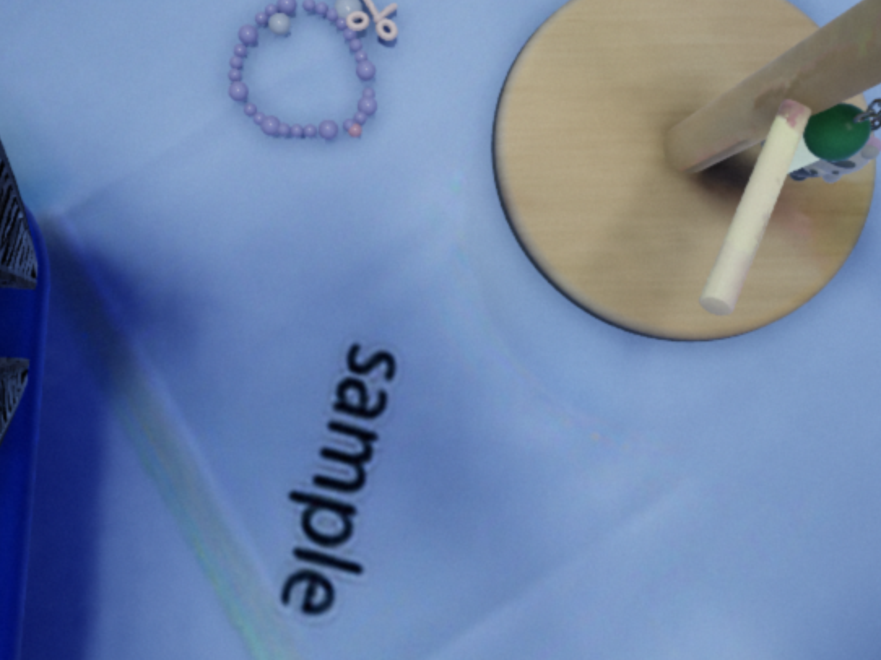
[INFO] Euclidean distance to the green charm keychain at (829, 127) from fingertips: 20.8cm
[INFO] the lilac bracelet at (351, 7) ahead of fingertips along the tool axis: 13.3cm
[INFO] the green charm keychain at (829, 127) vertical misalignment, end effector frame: 5.1cm up
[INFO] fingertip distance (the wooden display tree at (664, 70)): 24.6cm
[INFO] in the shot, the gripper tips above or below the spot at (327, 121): below
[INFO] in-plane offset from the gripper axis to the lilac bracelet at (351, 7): 6.2cm to the right and 12.1cm up
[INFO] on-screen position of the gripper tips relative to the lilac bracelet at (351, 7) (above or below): below
